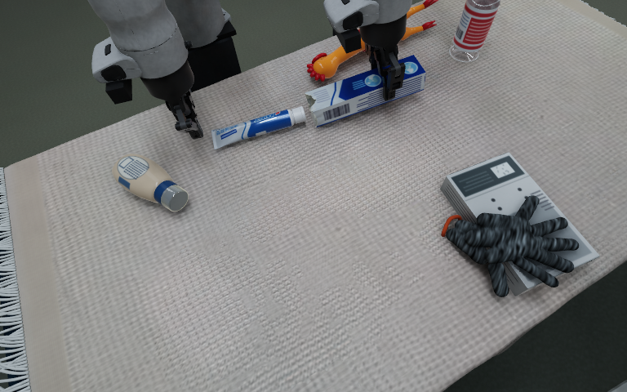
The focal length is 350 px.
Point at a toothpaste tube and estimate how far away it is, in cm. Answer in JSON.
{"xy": [220, 138], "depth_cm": 67.9}
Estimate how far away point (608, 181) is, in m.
0.613
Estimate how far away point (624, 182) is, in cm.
61.1
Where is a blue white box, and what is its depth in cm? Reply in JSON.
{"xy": [320, 104], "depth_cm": 66.2}
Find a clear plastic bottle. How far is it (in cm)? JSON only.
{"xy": [473, 26], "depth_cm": 70.5}
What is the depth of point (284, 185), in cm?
63.6
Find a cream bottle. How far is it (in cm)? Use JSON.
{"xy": [143, 182], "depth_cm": 59.1}
